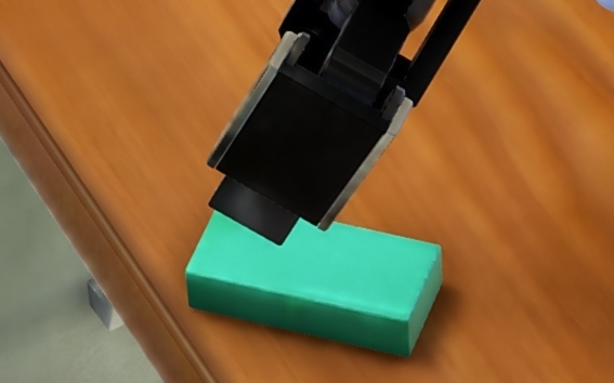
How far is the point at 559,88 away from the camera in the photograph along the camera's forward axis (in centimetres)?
122.9

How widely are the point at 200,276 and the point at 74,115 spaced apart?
0.083 m

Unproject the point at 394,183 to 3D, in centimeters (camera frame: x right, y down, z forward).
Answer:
(2.3, -0.2, 120.8)

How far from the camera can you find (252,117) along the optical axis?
1.032m

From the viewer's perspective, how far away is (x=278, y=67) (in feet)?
3.312

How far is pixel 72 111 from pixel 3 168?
0.656m

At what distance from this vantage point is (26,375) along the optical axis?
1.980 meters

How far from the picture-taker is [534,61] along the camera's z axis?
4.058 ft

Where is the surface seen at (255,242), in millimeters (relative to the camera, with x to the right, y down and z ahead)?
(-13, 13, 1176)

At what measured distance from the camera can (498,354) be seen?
45.85 inches

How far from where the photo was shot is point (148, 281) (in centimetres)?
118.8

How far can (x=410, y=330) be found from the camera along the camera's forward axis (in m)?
1.160

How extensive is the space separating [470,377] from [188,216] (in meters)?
0.094

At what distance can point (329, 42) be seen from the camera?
1058 millimetres

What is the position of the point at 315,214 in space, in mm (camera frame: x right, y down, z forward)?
(2, 5, 1057)

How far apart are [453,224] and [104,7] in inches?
5.07

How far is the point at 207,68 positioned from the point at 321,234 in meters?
0.084

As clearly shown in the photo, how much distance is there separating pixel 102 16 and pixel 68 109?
37 millimetres
